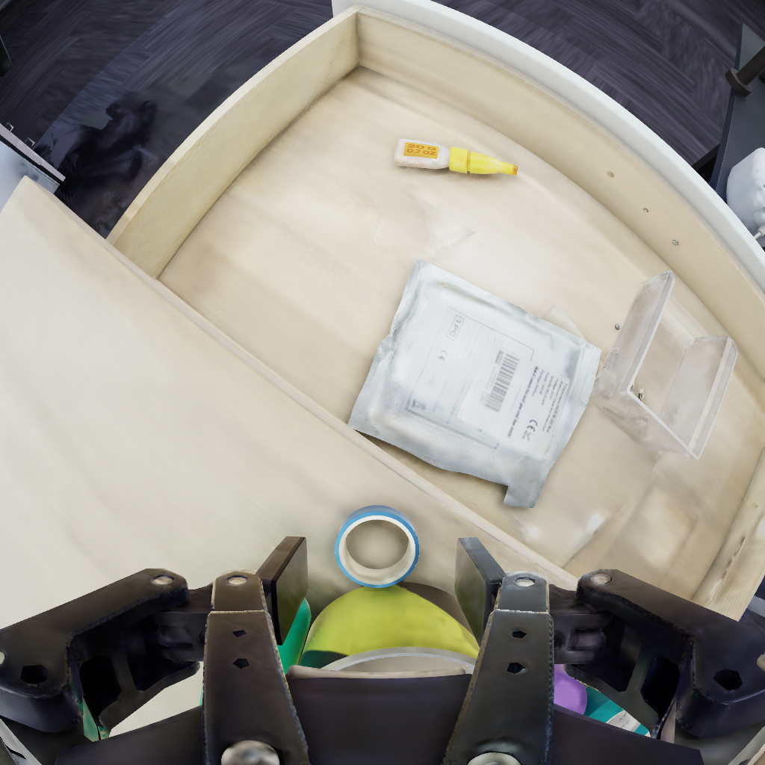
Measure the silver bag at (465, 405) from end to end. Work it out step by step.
Actual size ≈ 15.0 cm
Edges: (435, 466), (515, 305)
Size in the image = sqrt((515 - 435)^2 + (466 - 305)^2) = 180 px
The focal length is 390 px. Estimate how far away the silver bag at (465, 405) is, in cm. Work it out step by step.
Depth = focal length * actual size / size in the image = 390 * 15.0 / 180 = 32.5 cm
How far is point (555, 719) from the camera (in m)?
0.035
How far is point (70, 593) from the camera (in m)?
0.152
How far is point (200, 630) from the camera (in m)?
0.069
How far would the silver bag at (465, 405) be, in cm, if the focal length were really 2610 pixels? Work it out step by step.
Depth = focal length * actual size / size in the image = 2610 * 15.0 / 180 = 217.5 cm
